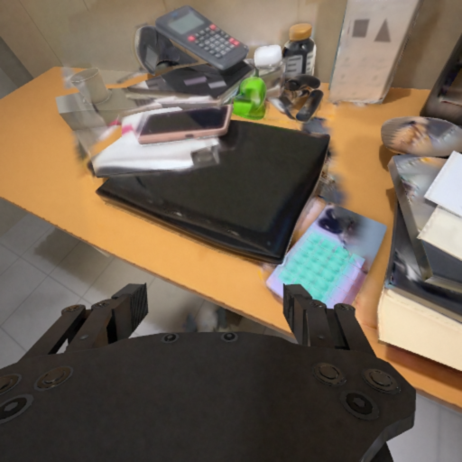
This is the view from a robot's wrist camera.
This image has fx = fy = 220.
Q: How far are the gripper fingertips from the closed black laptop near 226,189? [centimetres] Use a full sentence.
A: The separation between the fingertips and the closed black laptop near 226,189 measures 22.1 cm.
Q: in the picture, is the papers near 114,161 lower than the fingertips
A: No.
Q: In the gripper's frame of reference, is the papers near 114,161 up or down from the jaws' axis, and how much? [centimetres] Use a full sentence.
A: For the arm to point straight at the papers near 114,161, its up/down shift in the gripper's own frame is 12.5 cm up.
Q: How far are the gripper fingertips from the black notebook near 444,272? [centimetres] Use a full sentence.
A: The separation between the fingertips and the black notebook near 444,272 measures 20.7 cm.
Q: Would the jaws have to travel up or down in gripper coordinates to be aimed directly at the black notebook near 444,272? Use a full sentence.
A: In gripper coordinates, the vertical direction toward the black notebook near 444,272 is down.
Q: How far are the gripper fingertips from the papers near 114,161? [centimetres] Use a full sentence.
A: The separation between the fingertips and the papers near 114,161 measures 37.3 cm.
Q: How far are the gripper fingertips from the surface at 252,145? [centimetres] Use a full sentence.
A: The separation between the fingertips and the surface at 252,145 measures 29.2 cm.
